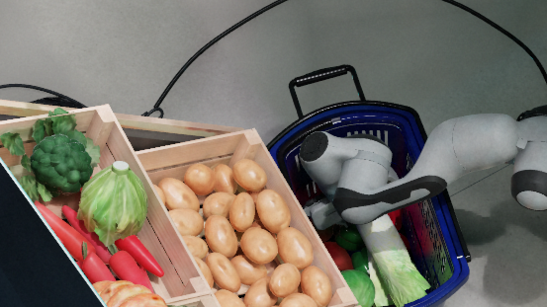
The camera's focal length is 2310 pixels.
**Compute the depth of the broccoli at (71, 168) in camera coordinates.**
Estimated at 4.13 metres.

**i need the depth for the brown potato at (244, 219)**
Somewhere near 4.48 metres.

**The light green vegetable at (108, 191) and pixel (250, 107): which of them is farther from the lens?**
Pixel (250, 107) is further.

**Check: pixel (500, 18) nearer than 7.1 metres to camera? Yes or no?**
yes

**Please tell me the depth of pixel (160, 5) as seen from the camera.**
Approximately 5.31 metres.

